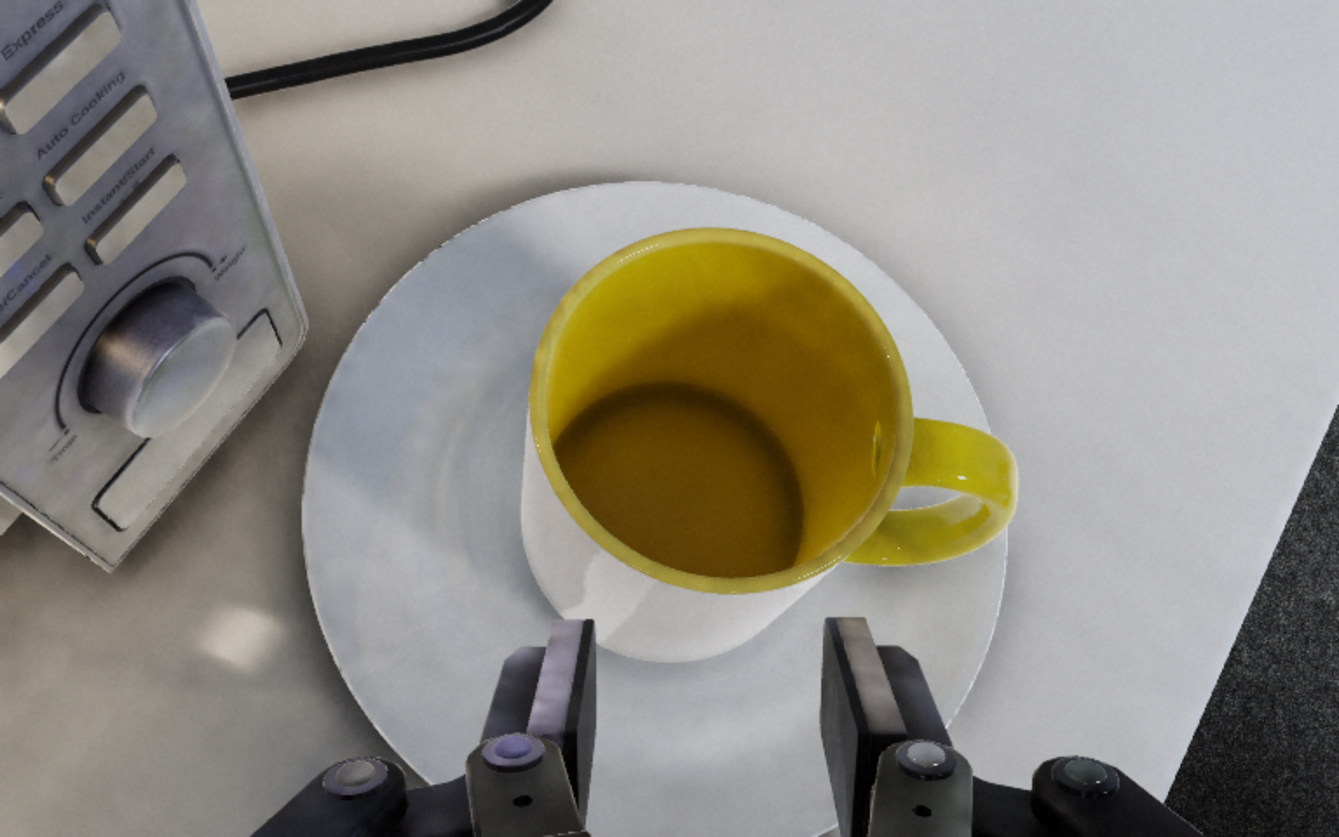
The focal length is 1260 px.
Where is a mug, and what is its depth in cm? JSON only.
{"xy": [740, 494], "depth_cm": 34.9}
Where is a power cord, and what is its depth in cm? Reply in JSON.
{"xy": [421, 49], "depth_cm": 38.7}
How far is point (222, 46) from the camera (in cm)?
38.6
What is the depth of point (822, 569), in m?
0.252
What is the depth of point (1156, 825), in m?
0.144
